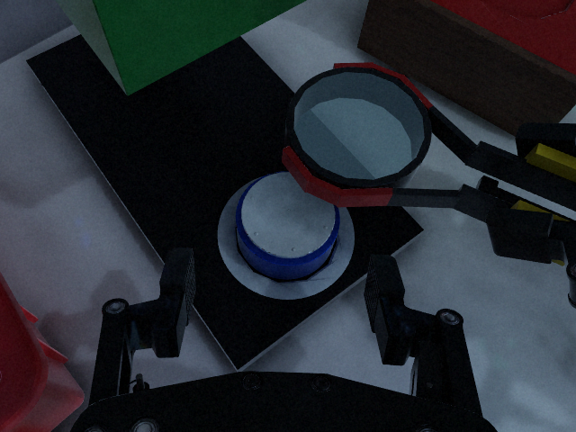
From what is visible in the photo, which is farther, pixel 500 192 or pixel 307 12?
pixel 307 12

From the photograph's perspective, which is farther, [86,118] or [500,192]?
[86,118]

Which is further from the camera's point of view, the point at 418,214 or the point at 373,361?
the point at 418,214

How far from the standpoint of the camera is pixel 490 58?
237mm

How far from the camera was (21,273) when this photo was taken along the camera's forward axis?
8.51 inches

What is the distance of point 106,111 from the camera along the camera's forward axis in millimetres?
242

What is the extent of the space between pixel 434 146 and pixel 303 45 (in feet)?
0.315

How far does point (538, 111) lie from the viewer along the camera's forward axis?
24.2 centimetres

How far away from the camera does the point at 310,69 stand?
27.6 cm

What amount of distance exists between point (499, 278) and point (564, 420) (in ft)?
0.205

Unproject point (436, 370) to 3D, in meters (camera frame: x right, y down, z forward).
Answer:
(0.038, 0.039, 0.125)

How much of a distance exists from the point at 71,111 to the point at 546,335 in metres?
0.249

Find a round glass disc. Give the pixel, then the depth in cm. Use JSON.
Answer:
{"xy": [364, 104], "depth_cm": 18.5}

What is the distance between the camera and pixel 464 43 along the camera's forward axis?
239 mm

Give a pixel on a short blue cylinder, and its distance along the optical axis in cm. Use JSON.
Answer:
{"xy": [272, 212], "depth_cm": 20.0}

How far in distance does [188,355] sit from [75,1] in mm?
148

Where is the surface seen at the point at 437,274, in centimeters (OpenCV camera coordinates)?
(6.9, 2.7, 22.8)

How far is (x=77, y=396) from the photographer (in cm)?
18.6

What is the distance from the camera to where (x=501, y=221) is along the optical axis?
0.157m
